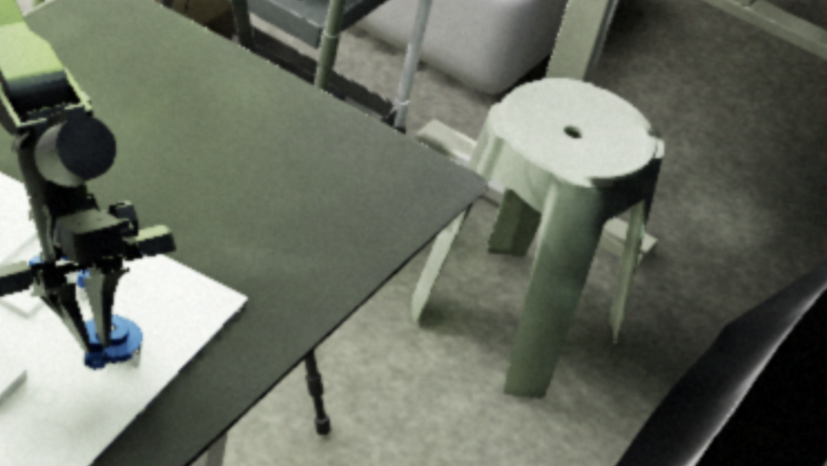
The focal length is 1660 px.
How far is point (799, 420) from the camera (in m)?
2.995
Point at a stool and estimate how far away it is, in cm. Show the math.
Pixel: (576, 179)
Edge pixels: (508, 394), (584, 82)
Span in the image = √((584 − 508)² + (394 − 82)²) = 321 px
Actual span ≈ 55.3 cm
Depth = focal length × actual span / span in the image = 1660 × 55.3 / 321 = 286.0 cm
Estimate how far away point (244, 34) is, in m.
2.382
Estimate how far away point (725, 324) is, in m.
3.157
